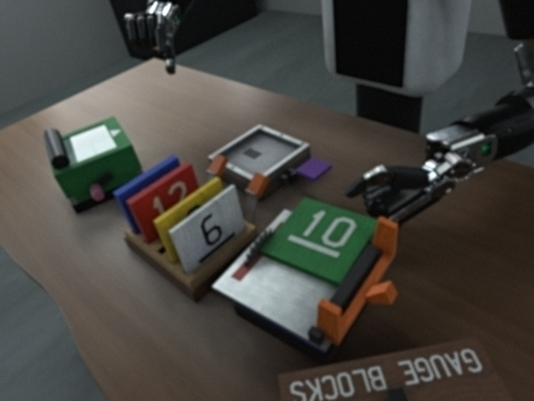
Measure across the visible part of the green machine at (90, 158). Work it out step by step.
Actual span ≈ 14.4 cm
Opposite edges: (53, 175), (130, 142)
Span in pixels = √((130 − 53)² + (175 − 142)²) = 84 px
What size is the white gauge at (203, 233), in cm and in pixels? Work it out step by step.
Actual span ≈ 11.3 cm
Opposite edges: (177, 253), (240, 207)
Span in pixels = √((240 − 177)² + (253 − 207)²) = 78 px
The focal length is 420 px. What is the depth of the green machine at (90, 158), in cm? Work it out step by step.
Depth = focal length × actual span ÷ span in pixels = 420 × 14.4 ÷ 84 = 72.0 cm
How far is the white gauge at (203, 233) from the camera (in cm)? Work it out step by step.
Depth = focal length × actual span ÷ span in pixels = 420 × 11.3 ÷ 78 = 60.8 cm
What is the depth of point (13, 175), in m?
0.93
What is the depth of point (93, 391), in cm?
131.8
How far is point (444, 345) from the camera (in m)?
0.38
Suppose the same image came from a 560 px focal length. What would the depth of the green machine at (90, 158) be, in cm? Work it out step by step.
Depth = focal length × actual span ÷ span in pixels = 560 × 14.4 ÷ 84 = 96.0 cm
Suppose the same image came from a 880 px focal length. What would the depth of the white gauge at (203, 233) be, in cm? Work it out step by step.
Depth = focal length × actual span ÷ span in pixels = 880 × 11.3 ÷ 78 = 127.5 cm
